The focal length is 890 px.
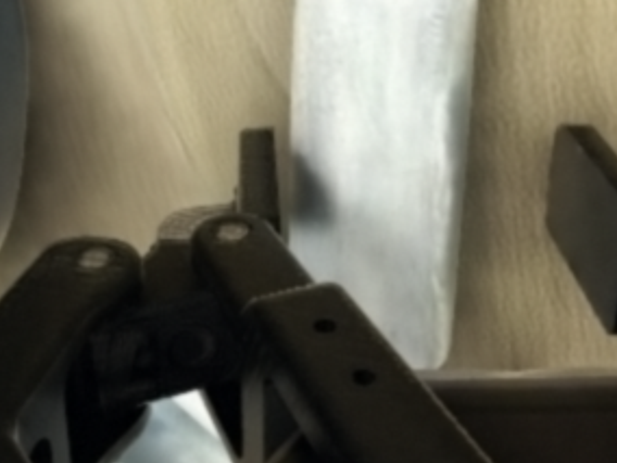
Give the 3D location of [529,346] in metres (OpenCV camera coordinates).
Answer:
(0.049, 0.025, 0.204)

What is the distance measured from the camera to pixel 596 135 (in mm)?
159

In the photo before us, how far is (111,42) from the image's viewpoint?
0.593 feet

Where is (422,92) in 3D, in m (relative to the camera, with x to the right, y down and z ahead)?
(0.019, -0.023, 0.148)

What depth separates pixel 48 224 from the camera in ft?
0.674

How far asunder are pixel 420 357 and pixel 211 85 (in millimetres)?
68

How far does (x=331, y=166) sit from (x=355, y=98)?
0.014 m

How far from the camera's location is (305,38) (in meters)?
0.151

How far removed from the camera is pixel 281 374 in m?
0.094

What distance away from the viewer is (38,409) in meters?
0.098

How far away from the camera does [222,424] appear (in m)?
0.124

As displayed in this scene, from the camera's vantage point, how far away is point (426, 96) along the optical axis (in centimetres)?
14.8

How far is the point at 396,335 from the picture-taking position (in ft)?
0.557

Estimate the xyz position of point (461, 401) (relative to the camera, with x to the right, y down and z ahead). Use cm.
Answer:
(1.6, 1.8, 9.8)
